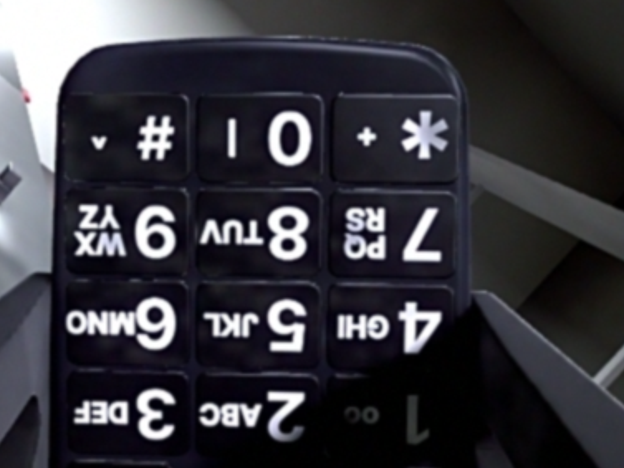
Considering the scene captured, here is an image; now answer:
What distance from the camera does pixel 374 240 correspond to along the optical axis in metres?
0.106

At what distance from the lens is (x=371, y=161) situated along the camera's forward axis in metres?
0.105

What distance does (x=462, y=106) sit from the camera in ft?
0.347

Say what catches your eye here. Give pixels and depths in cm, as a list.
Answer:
- grey tape dispenser (4, 187): 117.5 cm

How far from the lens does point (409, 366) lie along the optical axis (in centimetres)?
10.8

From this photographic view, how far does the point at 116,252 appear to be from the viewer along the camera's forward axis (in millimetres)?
105

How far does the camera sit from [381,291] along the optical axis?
10.7cm

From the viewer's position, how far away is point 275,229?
106mm

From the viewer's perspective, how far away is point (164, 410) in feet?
0.352

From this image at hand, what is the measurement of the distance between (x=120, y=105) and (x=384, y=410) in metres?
0.044

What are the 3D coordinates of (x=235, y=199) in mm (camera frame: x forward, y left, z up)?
(105, 8, 4)

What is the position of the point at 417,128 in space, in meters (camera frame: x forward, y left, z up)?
(0.105, -0.011, 0.011)

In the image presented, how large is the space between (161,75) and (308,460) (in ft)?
0.150
